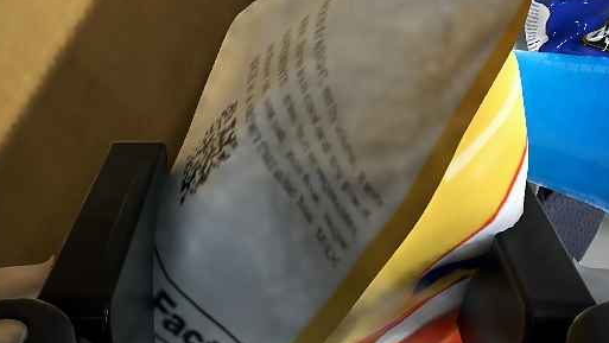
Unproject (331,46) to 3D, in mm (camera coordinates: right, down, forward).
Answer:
(3, -13, 81)

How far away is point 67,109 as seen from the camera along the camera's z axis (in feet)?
1.206

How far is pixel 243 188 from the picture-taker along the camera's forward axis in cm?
8.6

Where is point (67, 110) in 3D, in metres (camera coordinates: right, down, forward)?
(-0.113, -0.029, 0.368)

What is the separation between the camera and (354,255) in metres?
0.075

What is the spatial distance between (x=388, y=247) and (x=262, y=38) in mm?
40

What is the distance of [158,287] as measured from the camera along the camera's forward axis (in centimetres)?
9.3

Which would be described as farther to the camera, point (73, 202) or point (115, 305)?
point (73, 202)

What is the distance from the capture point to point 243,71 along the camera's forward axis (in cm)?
9.7

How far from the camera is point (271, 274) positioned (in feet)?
0.284

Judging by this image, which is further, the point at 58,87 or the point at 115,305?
the point at 58,87

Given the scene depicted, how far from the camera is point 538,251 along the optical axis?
7.9 centimetres

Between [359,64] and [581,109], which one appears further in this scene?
[581,109]

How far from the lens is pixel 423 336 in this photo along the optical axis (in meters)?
0.105

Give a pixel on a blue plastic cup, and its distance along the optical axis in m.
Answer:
(587, 135), 0.358 m

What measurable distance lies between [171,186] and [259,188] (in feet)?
0.058

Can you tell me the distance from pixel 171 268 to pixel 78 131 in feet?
0.999
